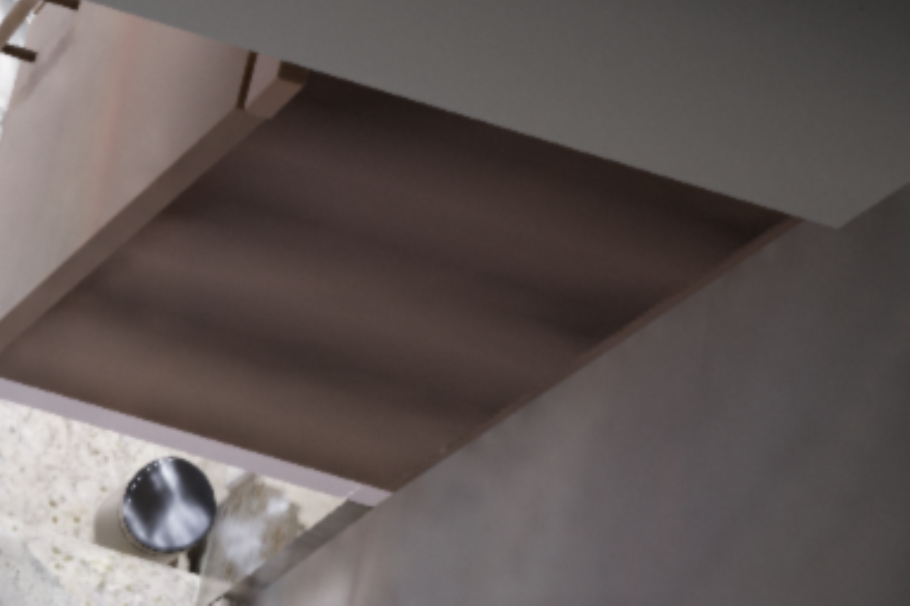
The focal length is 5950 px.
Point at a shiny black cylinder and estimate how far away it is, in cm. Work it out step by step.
Pixel: (169, 497)
Endpoints: (126, 480), (183, 551)
Apparent size = √((183 − 126)² + (551 − 480)²) = 91 px
Physical size ≈ 7.0 cm
Depth = focal length × physical size ÷ apparent size = 5950 × 7.0 ÷ 91 = 457.7 cm
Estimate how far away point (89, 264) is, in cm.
366.1
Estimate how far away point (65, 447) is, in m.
4.72
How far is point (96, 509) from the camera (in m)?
4.72
